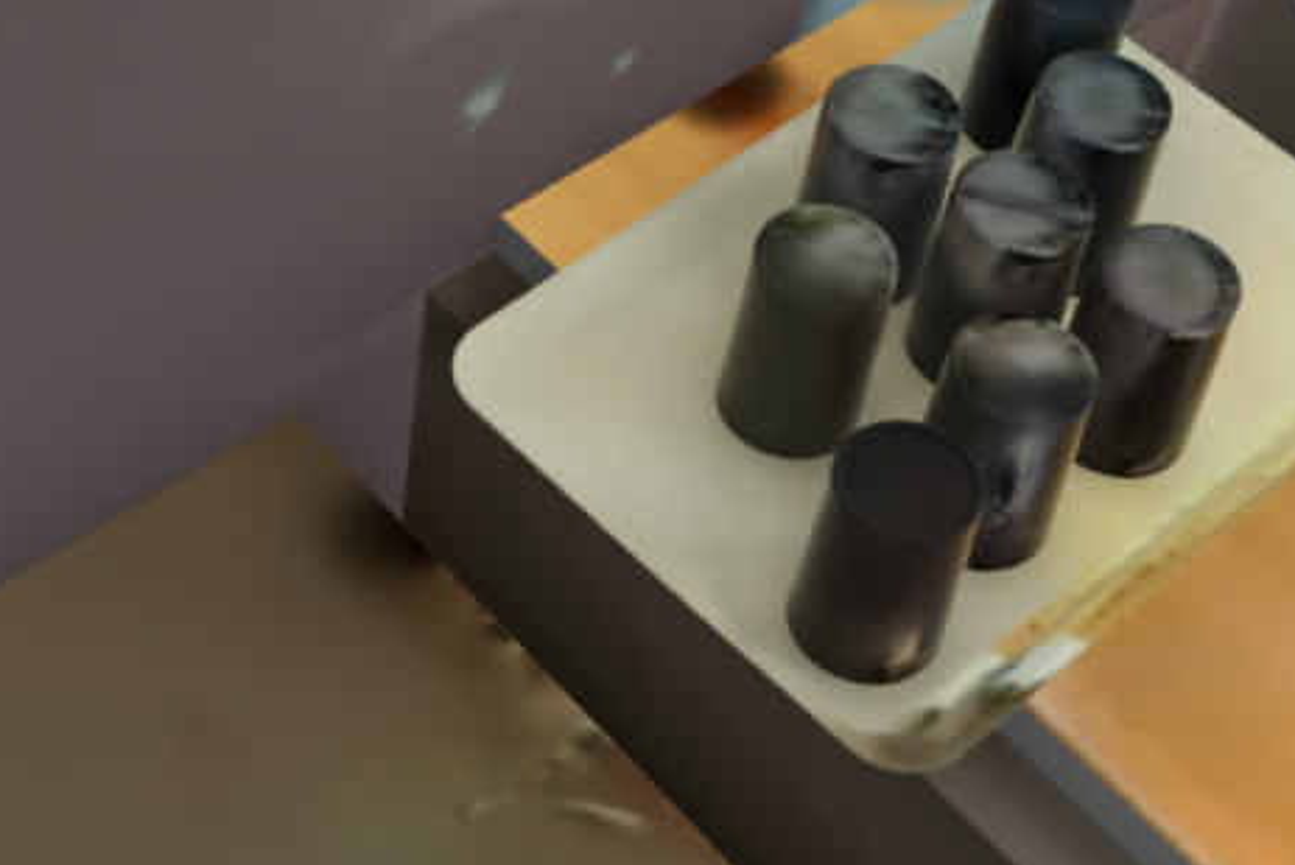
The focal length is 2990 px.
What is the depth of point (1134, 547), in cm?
136.2
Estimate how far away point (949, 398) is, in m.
1.295
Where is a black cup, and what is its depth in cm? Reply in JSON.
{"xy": [879, 496], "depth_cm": 124.8}
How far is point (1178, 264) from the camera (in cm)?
133.8
